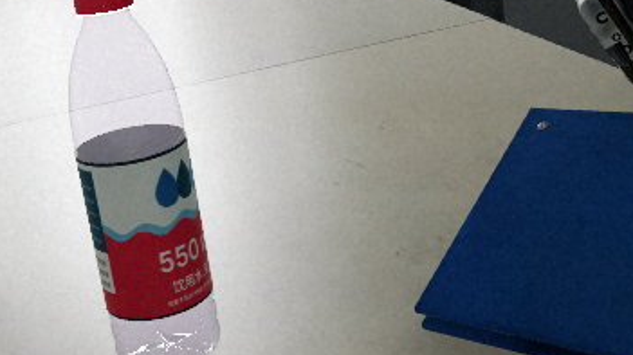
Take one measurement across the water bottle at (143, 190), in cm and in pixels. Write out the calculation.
Physical size ~ 6.1 cm
Edges: (85, 202), (194, 181)
Size in pixels = sqrt((194 - 85)**2 + (202 - 181)**2) = 111 px
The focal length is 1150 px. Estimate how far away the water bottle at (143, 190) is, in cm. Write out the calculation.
Distance = focal length * physical size / size in pixels = 1150 * 6.1 / 111 = 63.2 cm
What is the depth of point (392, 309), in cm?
70.2
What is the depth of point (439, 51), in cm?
125.6
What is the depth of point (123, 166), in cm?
61.9
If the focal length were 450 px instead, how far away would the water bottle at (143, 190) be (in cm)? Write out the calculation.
Distance = focal length * physical size / size in pixels = 450 * 6.1 / 111 = 24.7 cm
